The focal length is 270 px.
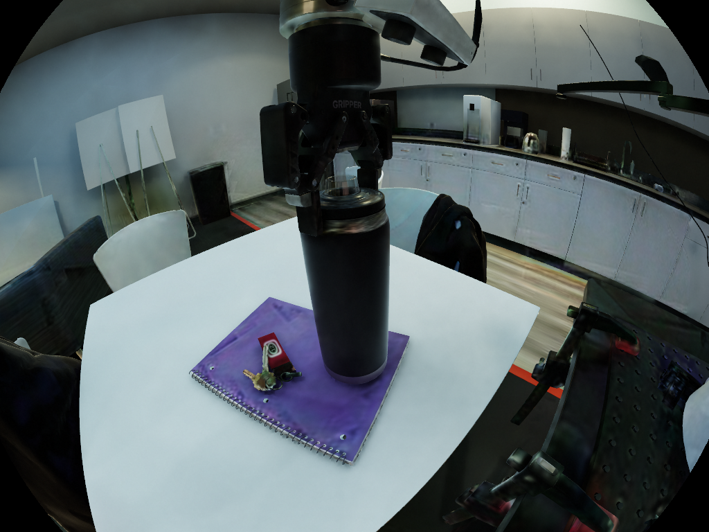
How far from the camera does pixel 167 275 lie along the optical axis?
595 mm

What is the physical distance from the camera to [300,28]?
14.7cm

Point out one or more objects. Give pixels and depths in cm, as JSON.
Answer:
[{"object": "black flask", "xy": [360, 303], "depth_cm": 25.1}, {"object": "keys", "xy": [260, 382], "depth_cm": 31.3}]

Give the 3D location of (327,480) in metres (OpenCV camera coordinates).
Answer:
(-0.028, 0.221, 0.219)

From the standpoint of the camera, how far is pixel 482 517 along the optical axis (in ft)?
0.489

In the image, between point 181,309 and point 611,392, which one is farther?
point 181,309

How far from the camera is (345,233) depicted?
217 millimetres

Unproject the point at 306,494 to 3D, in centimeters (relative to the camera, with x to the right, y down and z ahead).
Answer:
(-4.9, 23.1, 20.5)

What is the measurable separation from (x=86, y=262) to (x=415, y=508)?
2.207 m

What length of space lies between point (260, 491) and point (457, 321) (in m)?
0.372

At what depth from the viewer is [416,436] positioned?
259 millimetres

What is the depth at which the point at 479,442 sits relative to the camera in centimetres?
82.4

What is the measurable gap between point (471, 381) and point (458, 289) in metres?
0.212

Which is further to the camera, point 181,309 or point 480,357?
point 181,309

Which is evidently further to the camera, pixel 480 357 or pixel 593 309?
pixel 480 357

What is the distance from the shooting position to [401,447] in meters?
0.250

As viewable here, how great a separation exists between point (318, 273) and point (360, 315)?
0.058 m

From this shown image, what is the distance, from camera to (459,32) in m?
0.131
